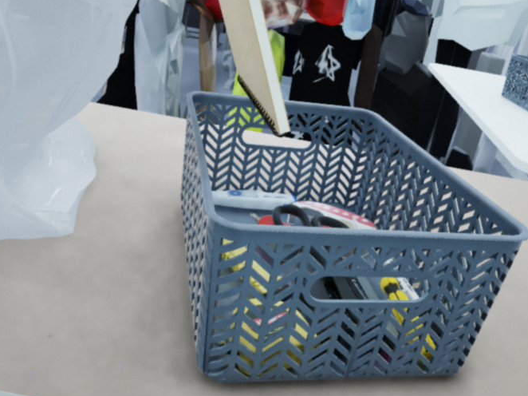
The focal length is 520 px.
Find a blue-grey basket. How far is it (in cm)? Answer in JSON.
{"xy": [210, 306], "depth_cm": 32.6}
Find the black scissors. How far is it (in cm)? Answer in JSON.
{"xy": [293, 207], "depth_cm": 52.1}
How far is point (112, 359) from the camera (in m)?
0.355
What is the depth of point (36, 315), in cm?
38.3
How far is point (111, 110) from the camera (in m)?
0.853
